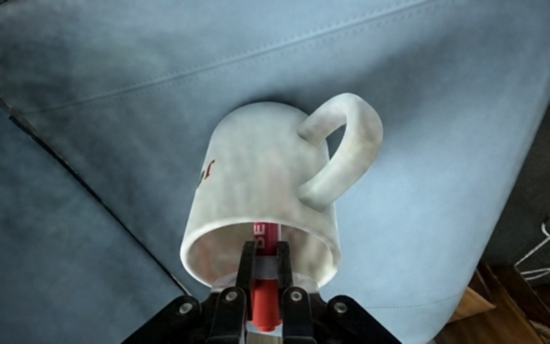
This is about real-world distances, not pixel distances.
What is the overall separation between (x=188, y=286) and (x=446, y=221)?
13.54 inches

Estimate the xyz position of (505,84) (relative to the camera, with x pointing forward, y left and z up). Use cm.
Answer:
(17.5, -15.9, 6.0)

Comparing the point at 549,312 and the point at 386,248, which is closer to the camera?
the point at 386,248

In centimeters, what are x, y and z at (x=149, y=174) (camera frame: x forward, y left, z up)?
(23.4, 11.6, -0.2)

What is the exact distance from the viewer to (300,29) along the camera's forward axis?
0.143 m

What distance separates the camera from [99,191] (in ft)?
0.850

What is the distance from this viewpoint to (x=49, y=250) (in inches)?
8.83

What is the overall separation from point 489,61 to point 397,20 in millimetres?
74

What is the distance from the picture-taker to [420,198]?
0.792 ft

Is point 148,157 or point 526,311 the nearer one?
point 148,157

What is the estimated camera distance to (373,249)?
0.958ft

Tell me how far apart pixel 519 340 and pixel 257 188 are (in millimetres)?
1218

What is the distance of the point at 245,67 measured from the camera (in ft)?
0.540

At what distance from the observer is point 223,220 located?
11.4 centimetres

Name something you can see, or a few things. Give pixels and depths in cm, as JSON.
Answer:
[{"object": "white mug", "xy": [275, 150], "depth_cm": 14.3}]

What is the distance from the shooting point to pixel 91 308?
25.7 cm

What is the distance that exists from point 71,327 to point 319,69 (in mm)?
317

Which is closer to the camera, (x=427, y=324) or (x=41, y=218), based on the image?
(x=41, y=218)
